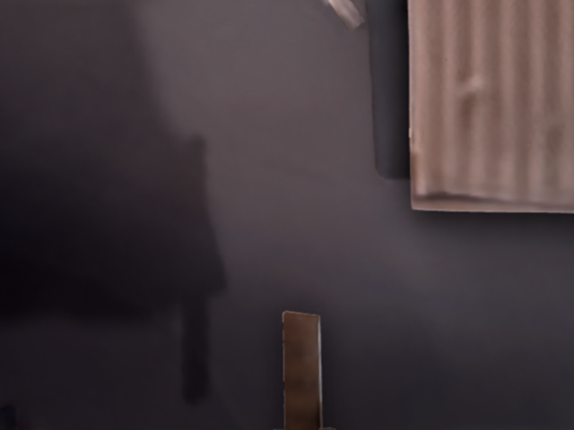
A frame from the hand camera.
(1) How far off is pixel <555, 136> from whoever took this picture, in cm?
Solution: 13.1 cm
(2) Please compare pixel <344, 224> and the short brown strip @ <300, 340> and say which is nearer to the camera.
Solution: the short brown strip @ <300, 340>
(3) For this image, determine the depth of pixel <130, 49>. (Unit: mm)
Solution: 151 mm
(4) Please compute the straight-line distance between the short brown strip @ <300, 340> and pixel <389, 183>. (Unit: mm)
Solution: 52 mm
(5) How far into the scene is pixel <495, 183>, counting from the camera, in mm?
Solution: 131 mm
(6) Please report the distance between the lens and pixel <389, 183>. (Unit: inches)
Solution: 5.7 in
